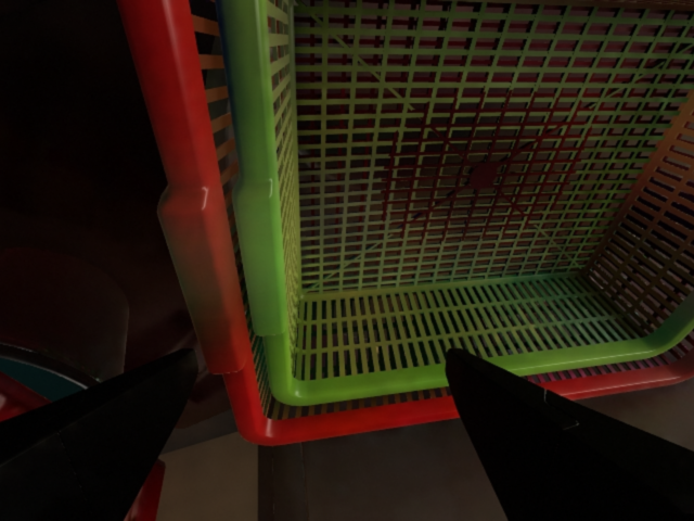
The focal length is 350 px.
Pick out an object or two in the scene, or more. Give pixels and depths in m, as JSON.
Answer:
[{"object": "red plastic basket", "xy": [171, 25], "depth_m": 0.082}, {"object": "green plastic basket", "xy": [253, 71], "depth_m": 0.103}]

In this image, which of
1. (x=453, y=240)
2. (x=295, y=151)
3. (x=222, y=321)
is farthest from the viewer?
(x=453, y=240)

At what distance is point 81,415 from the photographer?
7.1cm

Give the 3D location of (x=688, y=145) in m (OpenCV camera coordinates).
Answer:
(0.218, -0.073, 0.234)

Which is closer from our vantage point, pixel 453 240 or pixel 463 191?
pixel 453 240

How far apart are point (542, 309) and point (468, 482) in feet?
0.475

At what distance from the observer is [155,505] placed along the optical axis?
0.439 m

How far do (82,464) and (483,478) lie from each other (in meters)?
0.274

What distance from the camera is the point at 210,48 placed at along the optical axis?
33.7 centimetres

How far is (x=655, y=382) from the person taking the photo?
10.55 inches

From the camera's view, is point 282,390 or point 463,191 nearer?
point 282,390

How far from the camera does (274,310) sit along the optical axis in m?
0.161

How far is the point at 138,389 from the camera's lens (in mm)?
88

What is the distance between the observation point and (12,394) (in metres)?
0.313

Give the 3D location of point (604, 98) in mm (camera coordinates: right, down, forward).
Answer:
(155, -98, 219)

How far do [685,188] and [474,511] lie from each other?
0.853 ft

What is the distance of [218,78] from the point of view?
17.4 centimetres

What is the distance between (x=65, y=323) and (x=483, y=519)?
0.430 m
